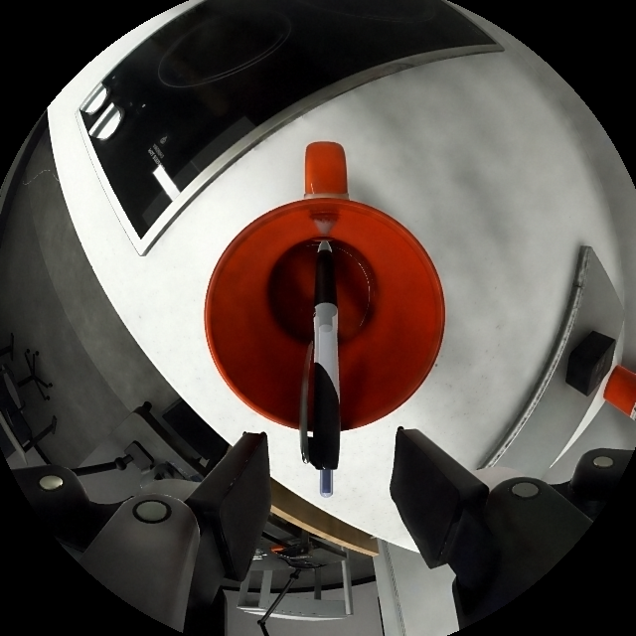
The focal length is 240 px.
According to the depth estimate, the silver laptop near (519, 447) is 188 millimetres from the camera.
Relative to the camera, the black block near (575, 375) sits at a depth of 148 millimetres.
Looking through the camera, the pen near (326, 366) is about 89 millimetres away.
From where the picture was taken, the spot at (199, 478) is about 286 millimetres away.
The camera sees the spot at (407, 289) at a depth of 98 millimetres.
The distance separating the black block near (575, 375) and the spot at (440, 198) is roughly 256 millimetres.
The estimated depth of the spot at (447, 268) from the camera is 163 millimetres.
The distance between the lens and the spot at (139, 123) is 122 millimetres.
